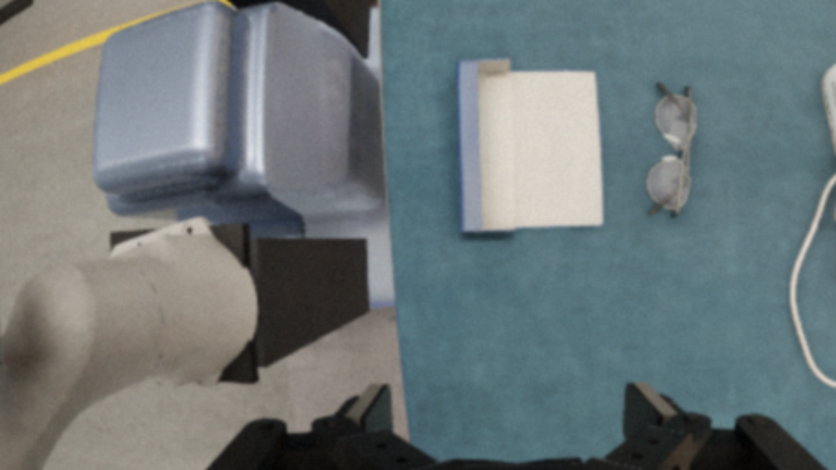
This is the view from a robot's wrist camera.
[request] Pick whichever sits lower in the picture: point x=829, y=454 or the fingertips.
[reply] Point x=829, y=454 is lower in the picture.
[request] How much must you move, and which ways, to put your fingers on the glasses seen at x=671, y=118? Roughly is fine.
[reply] Head 7 inches to the right, 7 inches up and 12 inches forward.
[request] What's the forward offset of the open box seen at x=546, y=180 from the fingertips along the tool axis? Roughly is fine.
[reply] Still 12 inches.
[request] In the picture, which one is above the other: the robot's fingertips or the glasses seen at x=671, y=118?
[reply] In the picture, the glasses seen at x=671, y=118 is above the robot's fingertips.
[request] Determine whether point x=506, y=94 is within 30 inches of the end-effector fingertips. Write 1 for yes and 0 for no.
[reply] 1
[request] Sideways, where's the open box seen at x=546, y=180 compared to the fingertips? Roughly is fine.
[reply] 2 inches to the right.
